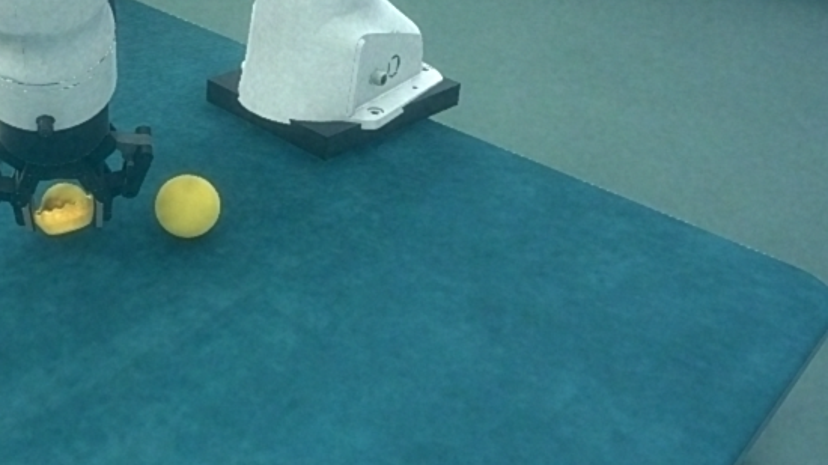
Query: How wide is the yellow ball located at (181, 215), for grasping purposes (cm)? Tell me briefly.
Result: Something like 4.9 cm.
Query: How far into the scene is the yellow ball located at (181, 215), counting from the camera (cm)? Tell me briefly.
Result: Estimated at 77.7 cm.
